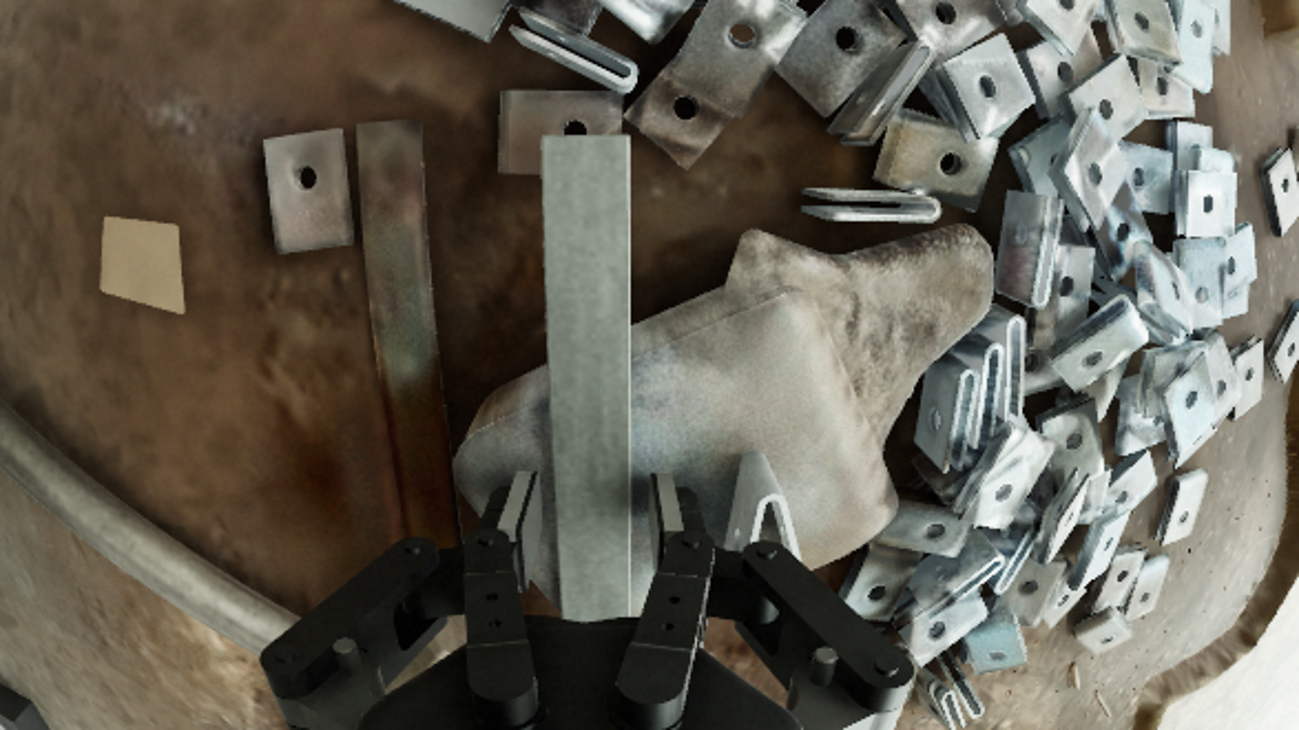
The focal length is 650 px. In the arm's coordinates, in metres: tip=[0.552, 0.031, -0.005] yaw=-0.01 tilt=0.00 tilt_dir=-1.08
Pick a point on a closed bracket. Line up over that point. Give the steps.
Closed bracket: at (707, 54)
Going straight down, the gripper lands at: (594, 501)
Offset right in the picture: about 0.035 m
Offset up in the picture: about 0.140 m
Picture right, in the arm's axes = (cos(yaw), sin(yaw)) = (cos(-0.01), sin(-0.01)) = (1.000, -0.010)
Picture up, in the arm's axes = (-sin(yaw), cos(yaw)) = (0.010, 1.000)
Move = offset right * picture right + offset up * picture up = 0.035 * (1.000, -0.010) + 0.140 * (0.010, 1.000) = (0.036, 0.140) m
New position = tip + move = (0.552, 0.031) + (0.036, 0.140) = (0.588, 0.171) m
Length of the move = sqrt(0.036^2 + 0.140^2) = 0.145 m
Lined up before moving (within 0.02 m)? 0.145 >= 0.02, so no
